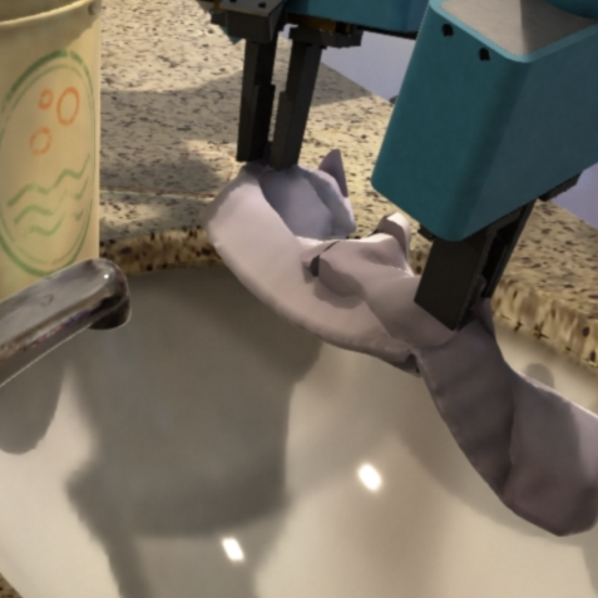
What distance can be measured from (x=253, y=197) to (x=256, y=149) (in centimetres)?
4.5

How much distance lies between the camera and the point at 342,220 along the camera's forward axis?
77.8cm

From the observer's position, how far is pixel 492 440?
2.126 ft

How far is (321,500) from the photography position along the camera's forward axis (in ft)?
2.716

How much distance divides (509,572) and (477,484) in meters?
0.056

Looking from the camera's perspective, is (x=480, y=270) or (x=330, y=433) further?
(x=330, y=433)

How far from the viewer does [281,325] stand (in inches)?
33.79

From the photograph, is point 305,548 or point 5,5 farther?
point 305,548

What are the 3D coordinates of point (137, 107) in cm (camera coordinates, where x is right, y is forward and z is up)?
(-11.7, 103.8, 13.9)

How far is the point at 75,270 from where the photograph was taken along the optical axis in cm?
57.4

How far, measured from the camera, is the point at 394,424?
0.831 meters

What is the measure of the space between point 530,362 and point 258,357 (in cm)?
16.8

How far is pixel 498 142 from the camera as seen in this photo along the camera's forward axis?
1.701 ft

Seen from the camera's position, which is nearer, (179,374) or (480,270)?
(480,270)

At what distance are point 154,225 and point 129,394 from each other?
0.100 metres

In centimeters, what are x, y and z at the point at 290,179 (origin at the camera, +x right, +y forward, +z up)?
(-0.5, 76.3, 6.3)

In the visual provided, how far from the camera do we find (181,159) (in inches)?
37.18
